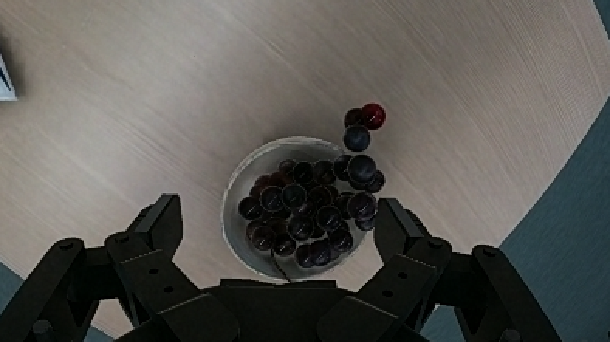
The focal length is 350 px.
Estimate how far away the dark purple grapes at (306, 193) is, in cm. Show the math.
Physical size ~ 8.3 cm
Opposite edges: (283, 161), (348, 252)
Size in pixels = sqrt((348 - 283)**2 + (252 - 161)**2) = 112 px
Depth = focal length * physical size / size in pixels = 350 * 8.3 / 112 = 25.9 cm
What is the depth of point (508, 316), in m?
0.070
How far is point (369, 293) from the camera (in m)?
0.075
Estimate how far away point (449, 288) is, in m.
0.100
